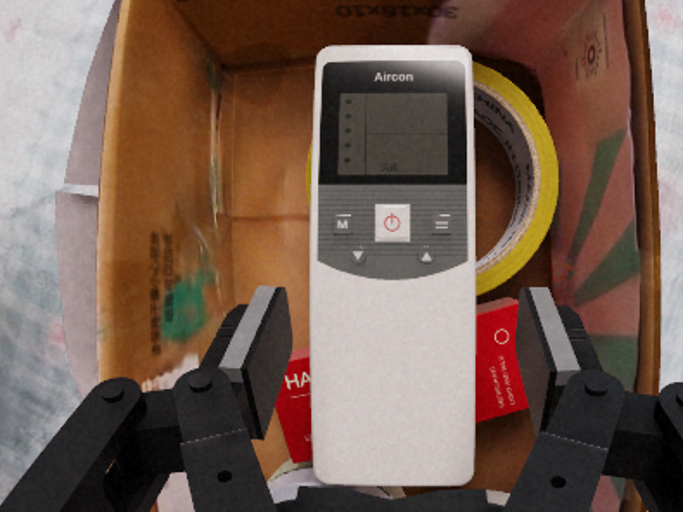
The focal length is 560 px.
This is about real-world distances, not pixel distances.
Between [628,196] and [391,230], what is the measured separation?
75mm

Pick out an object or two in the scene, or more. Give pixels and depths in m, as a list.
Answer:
- white remote (396, 199): 0.179 m
- yellow tape roll (540, 177): 0.191 m

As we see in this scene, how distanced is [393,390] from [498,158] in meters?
0.11

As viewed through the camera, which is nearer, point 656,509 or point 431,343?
point 656,509

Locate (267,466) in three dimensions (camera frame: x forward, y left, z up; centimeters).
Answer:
(24.5, 3.6, -9.7)

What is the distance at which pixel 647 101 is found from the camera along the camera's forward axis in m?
0.14

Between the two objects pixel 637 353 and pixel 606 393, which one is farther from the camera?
pixel 637 353

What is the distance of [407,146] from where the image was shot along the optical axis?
17.9 cm

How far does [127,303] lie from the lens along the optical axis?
16.6 centimetres

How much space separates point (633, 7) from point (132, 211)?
0.17 metres

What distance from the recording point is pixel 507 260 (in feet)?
0.63

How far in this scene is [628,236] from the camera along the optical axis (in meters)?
0.15

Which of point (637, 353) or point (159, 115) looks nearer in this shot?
point (637, 353)

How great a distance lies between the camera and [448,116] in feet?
0.58

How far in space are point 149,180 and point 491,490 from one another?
190 millimetres

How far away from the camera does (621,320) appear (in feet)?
0.51

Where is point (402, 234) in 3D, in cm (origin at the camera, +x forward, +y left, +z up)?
(17.8, -1.9, 0.7)

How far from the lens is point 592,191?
0.583ft
